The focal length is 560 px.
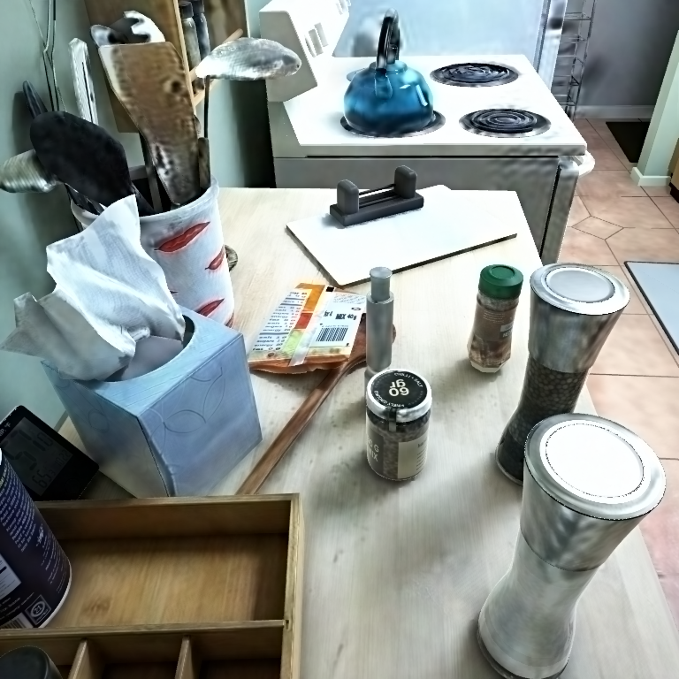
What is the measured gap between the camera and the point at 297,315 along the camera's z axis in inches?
25.16

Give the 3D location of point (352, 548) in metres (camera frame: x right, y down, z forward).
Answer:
(0.010, 0.166, 0.445)

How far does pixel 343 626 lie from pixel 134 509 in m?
0.177

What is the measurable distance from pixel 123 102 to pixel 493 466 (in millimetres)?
488

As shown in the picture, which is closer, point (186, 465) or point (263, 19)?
point (186, 465)

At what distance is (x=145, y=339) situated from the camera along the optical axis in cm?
44.2

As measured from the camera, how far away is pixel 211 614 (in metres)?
0.399

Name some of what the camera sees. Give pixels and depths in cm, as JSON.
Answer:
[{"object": "black spoon", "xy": [80, 159], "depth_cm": 46.3}, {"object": "blue tissue box", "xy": [203, 421], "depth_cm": 44.8}, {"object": "white spatula", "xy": [76, 46], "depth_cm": 49.0}]

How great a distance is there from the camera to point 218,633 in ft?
1.152

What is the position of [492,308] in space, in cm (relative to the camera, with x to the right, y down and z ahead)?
(14.8, -3.0, 54.5)

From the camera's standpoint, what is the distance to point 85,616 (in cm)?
40.0

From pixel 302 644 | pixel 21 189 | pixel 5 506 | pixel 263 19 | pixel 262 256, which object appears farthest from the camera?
pixel 263 19

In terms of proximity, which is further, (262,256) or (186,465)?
(262,256)

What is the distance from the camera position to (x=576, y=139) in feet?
3.667

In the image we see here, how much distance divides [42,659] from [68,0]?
1.949ft

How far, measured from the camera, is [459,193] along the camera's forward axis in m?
0.958

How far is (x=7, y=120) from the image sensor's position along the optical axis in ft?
1.578

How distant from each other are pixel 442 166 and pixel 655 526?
3.604 ft
